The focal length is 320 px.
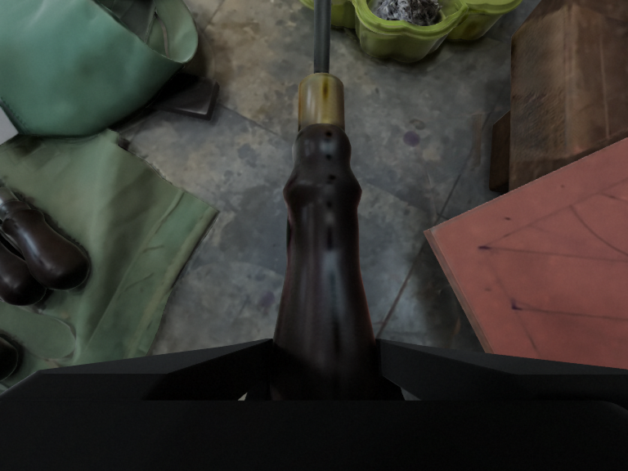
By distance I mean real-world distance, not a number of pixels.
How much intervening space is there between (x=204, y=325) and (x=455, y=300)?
0.812ft

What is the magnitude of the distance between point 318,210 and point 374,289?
0.23 meters

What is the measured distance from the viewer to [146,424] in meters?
0.03

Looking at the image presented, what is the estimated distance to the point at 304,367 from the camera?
87 millimetres

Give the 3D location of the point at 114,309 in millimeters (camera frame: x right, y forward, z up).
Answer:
(-189, 302, -70)

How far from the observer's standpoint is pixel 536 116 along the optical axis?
234mm

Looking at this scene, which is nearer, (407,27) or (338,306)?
(338,306)

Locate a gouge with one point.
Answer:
(330,319)

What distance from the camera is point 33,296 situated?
0.29m

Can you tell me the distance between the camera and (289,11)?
354 mm

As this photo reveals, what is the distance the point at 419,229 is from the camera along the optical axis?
32.3 cm

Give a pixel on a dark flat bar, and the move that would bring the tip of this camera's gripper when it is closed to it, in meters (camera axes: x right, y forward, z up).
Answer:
(192, 93), offset (-0.128, 0.218, 0.188)

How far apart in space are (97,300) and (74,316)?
0.03 m

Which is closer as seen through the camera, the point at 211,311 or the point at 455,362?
the point at 455,362

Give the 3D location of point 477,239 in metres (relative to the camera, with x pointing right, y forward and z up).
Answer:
(0.090, 0.176, -0.002)

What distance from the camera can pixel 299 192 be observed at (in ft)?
0.33

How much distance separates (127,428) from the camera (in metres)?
0.03

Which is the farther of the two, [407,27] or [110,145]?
[110,145]

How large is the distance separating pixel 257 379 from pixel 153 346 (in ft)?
0.91
